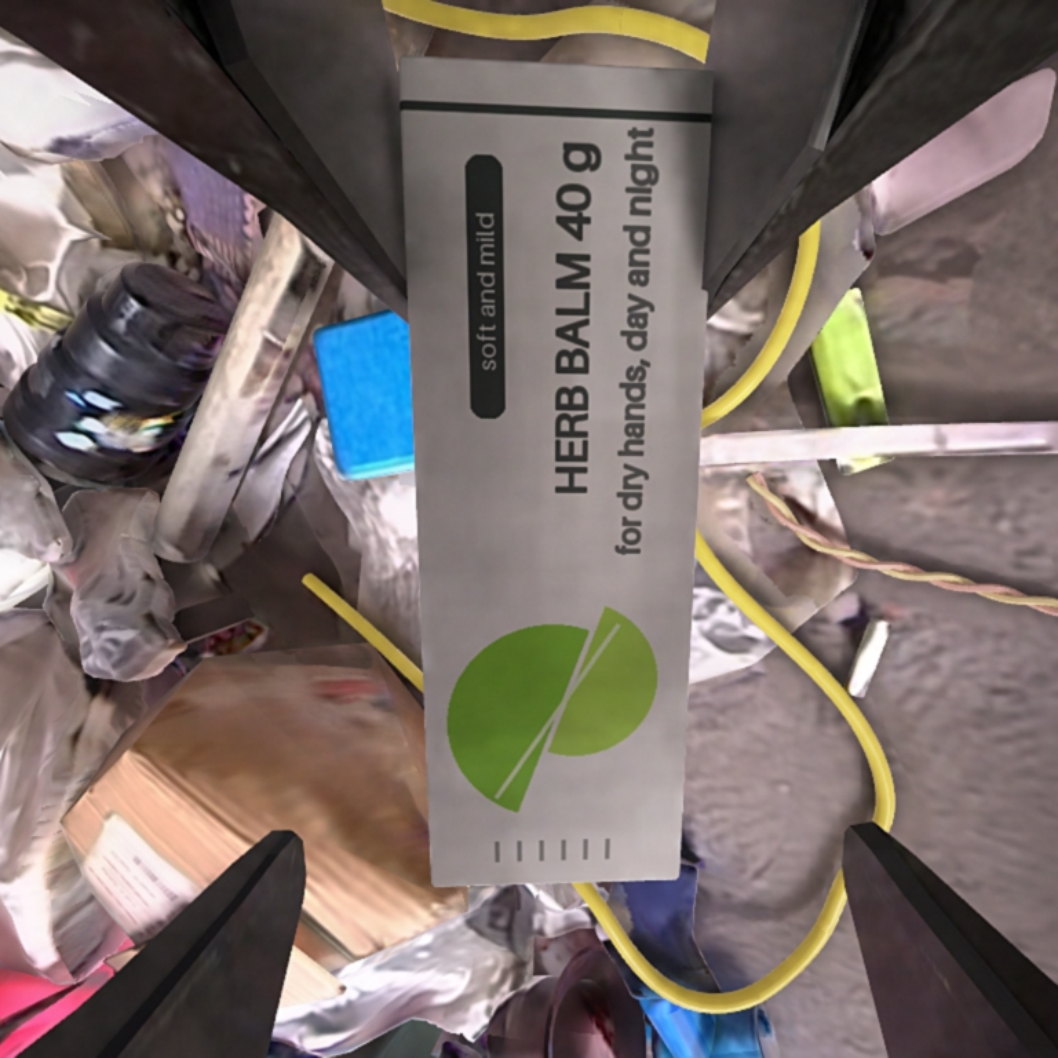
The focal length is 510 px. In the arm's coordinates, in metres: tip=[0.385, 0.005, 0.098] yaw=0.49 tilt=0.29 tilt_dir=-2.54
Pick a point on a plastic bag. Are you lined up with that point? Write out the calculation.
Plastic bag: at (98, 613)
Spot straight below the gripper: (597, 849)
Offset right in the picture ≈ -0.274 m
Offset up in the picture ≈ -0.010 m (measured in the arm's xy plane; from this camera angle, the point appears above the landing spot)
Picture right, in the arm's axes = (cos(yaw), sin(yaw)) = (cos(0.49), sin(0.49)) = (0.882, 0.471)
Picture up, in the arm's axes = (-sin(yaw), cos(yaw)) = (-0.471, 0.882)
Move = offset right × picture right + offset up × picture up = -0.274 × (0.882, 0.471) + (-0.010) × (-0.471, 0.882) = (-0.237, -0.138) m
Target = tip + move = (0.385, 0.005) + (-0.237, -0.138) = (0.148, -0.133) m
Distance to move = √((-0.237)² + (-0.138)²) = 0.274 m
Lined up (within 0.02 m)? 0.274 ≥ 0.02, so no
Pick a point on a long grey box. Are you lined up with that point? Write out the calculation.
Long grey box: at (547, 575)
Spot straight below the gripper: (597, 849)
Offset right in the picture ≈ -0.009 m
Offset up in the picture ≈ 0.051 m
Picture right, in the arm's axes = (cos(yaw), sin(yaw)) = (cos(0.49), sin(0.49)) = (0.882, 0.471)
Picture up, in the arm's axes = (-sin(yaw), cos(yaw)) = (-0.471, 0.882)
Move = offset right × picture right + offset up × picture up = -0.009 × (0.882, 0.471) + 0.051 × (-0.471, 0.882) = (-0.032, 0.041) m
Target = tip + move = (0.385, 0.005) + (-0.032, 0.041) = (0.353, 0.046) m
Distance to move = √((-0.032)² + 0.041²) = 0.052 m
Lined up (within 0.02 m)? 0.052 ≥ 0.02, so no
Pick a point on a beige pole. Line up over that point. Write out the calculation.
Beige pole: at (183, 528)
Spot straight below the gripper: (597, 849)
Offset right in the picture ≈ -0.276 m
Offset up in the picture ≈ 0.024 m
Picture right, in the arm's axes = (cos(yaw), sin(yaw)) = (cos(0.49), sin(0.49)) = (0.882, 0.471)
Picture up, in the arm's axes = (-sin(yaw), cos(yaw)) = (-0.471, 0.882)
Move = offset right × picture right + offset up × picture up = -0.276 × (0.882, 0.471) + 0.024 × (-0.471, 0.882) = (-0.255, -0.109) m
Target = tip + move = (0.385, 0.005) + (-0.255, -0.109) = (0.130, -0.104) m
Distance to move = √((-0.255)² + (-0.109)²) = 0.277 m
Lined up to begin with (within 0.02 m)? 0.277 ≥ 0.02, so no
